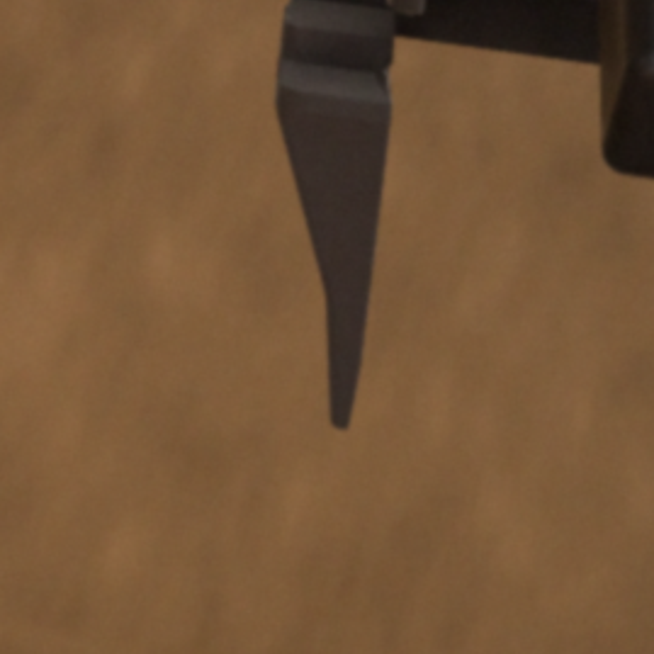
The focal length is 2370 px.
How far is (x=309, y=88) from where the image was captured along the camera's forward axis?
415 mm

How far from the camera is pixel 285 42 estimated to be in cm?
43.2

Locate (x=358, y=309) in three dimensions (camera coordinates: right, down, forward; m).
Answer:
(0.006, -0.003, 0.441)

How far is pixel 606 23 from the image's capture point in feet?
1.178

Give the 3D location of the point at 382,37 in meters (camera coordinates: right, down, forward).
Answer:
(0.010, -0.053, 0.431)

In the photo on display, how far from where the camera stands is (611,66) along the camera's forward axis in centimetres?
34.8

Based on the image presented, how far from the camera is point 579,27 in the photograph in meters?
0.456

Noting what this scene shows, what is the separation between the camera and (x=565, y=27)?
456 mm

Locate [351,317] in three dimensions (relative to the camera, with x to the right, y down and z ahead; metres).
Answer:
(0.005, -0.002, 0.443)

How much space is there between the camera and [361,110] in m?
0.412

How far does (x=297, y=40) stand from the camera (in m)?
0.430

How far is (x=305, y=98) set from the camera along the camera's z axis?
412mm
